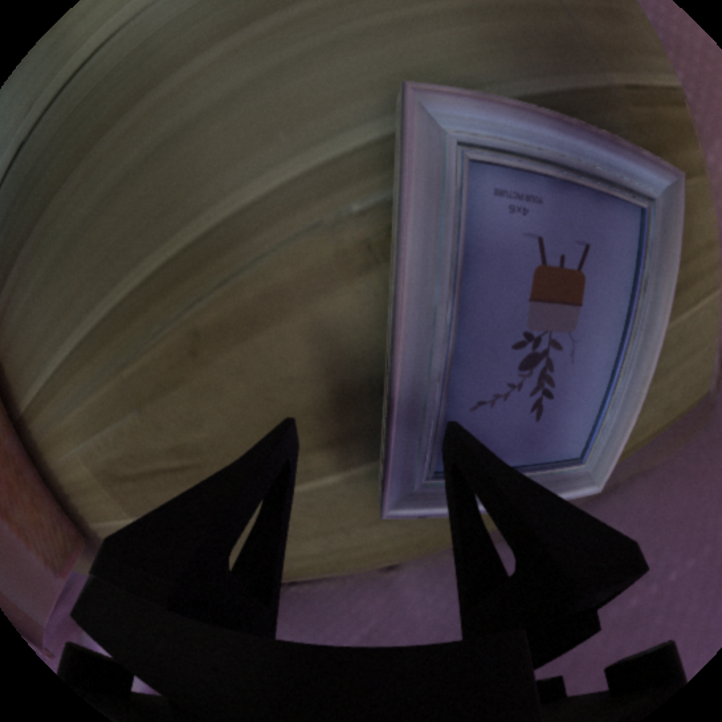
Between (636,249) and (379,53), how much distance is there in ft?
0.47

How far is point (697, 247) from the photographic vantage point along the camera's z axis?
0.338ft

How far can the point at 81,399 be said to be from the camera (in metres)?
0.16

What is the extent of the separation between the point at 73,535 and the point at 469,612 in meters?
0.44

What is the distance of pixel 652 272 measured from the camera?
0.10 meters

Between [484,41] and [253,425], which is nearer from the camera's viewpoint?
[484,41]

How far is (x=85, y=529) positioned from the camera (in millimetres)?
236

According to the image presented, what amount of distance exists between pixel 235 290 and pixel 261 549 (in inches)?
4.00

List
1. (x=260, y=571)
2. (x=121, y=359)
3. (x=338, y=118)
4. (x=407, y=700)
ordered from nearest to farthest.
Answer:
(x=407, y=700) → (x=260, y=571) → (x=338, y=118) → (x=121, y=359)

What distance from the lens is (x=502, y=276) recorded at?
0.364 feet

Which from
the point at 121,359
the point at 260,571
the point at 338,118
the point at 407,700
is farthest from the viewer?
the point at 121,359

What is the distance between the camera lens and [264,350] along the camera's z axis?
0.14 m

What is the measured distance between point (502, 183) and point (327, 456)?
0.495 feet

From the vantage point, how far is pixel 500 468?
7.0cm

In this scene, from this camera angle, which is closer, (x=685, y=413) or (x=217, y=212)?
(x=217, y=212)

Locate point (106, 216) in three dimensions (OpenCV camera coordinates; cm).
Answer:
(-13.1, -7.1, 11.1)

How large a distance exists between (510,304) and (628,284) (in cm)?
6.8

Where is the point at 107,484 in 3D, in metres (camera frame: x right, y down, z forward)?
(-0.212, 0.104, 0.190)

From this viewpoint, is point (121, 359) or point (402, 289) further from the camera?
point (121, 359)

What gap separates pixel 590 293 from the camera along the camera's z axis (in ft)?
0.36

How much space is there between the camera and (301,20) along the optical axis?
7.6 cm

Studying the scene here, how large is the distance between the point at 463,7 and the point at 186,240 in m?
0.17

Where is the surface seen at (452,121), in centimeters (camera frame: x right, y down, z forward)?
(3.1, -8.4, 8.5)
